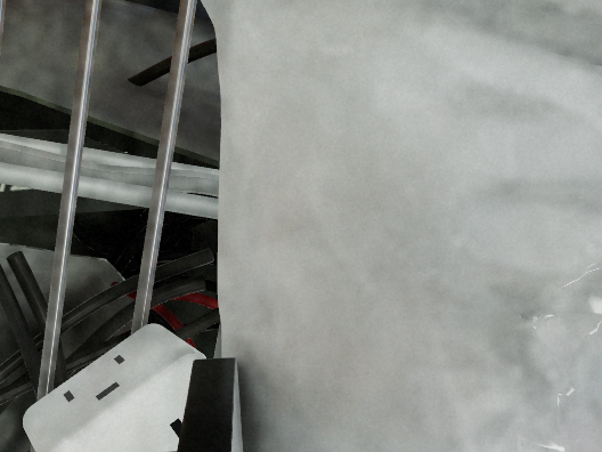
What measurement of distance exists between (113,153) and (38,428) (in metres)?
0.073

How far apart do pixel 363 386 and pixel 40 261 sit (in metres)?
0.224

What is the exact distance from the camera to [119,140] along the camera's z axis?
1.401 ft

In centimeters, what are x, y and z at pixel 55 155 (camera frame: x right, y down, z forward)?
(-5.7, -1.6, 23.2)

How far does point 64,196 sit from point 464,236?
0.395ft

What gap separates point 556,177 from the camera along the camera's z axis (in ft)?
0.403

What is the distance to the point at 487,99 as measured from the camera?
12.7 centimetres

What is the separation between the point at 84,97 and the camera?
0.709 feet

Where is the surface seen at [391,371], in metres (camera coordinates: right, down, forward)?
(0.012, 0.019, 0.132)

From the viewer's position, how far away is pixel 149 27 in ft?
1.595

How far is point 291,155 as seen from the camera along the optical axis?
141 mm

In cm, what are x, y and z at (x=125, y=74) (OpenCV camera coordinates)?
(-6.5, -5.6, 37.0)

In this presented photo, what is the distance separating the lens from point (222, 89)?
0.497 feet

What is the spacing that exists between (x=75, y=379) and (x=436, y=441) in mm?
114

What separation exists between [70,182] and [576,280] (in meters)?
0.131

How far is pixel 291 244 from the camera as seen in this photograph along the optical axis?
142 mm

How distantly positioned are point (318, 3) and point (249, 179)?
2.7cm

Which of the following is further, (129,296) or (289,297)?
(129,296)

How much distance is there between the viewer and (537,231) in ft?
0.405
